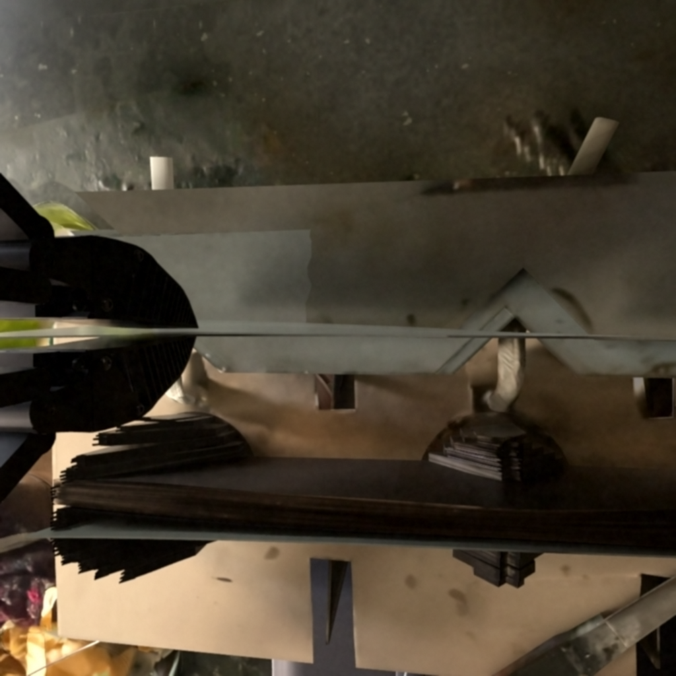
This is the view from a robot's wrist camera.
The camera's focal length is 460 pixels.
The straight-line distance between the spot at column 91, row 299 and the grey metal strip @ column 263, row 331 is 7.2cm.
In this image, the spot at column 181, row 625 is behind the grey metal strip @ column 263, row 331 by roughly 13.3cm.
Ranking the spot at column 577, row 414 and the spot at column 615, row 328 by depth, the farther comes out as the spot at column 577, row 414.
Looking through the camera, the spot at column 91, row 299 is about 12.0cm away.
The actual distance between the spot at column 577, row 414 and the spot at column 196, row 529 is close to 23.0cm.
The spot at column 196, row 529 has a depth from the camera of 23.4cm.
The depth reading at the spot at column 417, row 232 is 23.8cm.
